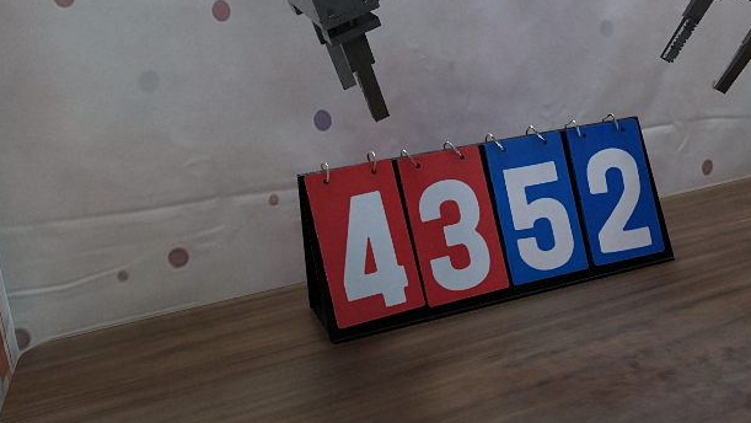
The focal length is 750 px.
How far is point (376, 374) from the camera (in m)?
0.591
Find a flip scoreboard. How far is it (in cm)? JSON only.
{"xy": [600, 218], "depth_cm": 74.9}
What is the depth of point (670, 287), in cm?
69.9
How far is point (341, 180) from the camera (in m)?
0.679
